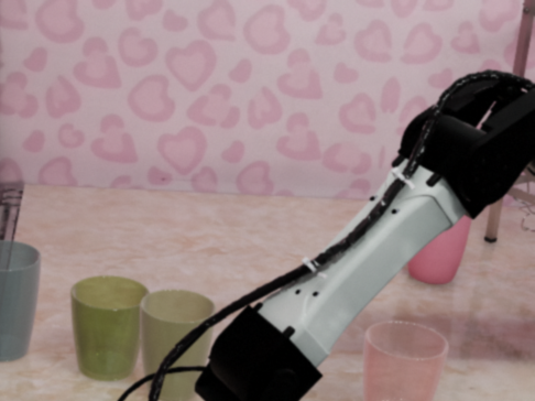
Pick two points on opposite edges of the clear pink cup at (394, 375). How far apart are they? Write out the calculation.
True size: about 7.6 cm
Endpoints: (363, 369), (438, 384)
Apparent size = sqrt((438 - 363)^2 + (384 - 369)^2) = 76 px
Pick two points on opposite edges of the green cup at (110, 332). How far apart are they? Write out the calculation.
True size: about 11.4 cm
Endpoints: (110, 275), (110, 380)
Apparent size = 380 - 275 = 105 px
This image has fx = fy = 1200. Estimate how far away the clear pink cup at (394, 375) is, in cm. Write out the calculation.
Depth = focal length * true size / apparent size = 1200 * 7.6 / 76 = 120.0 cm
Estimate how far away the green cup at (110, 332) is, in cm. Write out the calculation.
Depth = focal length * true size / apparent size = 1200 * 11.4 / 105 = 130.3 cm
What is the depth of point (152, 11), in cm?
172.7
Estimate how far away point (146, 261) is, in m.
1.550
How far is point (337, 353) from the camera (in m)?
1.359
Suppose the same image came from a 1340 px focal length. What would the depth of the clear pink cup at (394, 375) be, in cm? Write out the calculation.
Depth = focal length * true size / apparent size = 1340 * 7.6 / 76 = 134.0 cm
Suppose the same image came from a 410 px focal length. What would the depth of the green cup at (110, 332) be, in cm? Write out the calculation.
Depth = focal length * true size / apparent size = 410 * 11.4 / 105 = 44.5 cm
